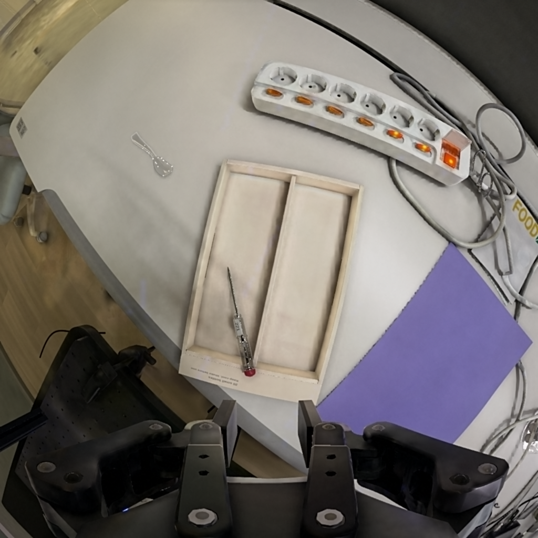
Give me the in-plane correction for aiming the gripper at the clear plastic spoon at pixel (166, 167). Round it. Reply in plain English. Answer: The offset is 15 cm left and 26 cm up.
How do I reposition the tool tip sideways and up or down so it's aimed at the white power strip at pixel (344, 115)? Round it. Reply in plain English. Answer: That's 10 cm right and 31 cm up.
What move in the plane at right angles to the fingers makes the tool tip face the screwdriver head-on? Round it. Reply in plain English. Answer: Just 3 cm left and 2 cm up.
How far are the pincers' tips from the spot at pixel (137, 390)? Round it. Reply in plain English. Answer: 31 cm.
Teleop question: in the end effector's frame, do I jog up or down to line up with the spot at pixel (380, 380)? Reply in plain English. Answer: For pointing at the spot at pixel (380, 380), the required vertical shift in the gripper's own frame is down.
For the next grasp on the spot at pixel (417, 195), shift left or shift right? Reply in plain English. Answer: From what I can see, right.
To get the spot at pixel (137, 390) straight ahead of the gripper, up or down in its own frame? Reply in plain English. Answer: In the gripper's frame, pointing straight at the spot at pixel (137, 390) requires the gripper to move down.
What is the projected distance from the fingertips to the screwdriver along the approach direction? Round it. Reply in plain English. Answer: About 18 cm.
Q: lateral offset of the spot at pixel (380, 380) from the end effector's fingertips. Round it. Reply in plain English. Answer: 16 cm right or so.
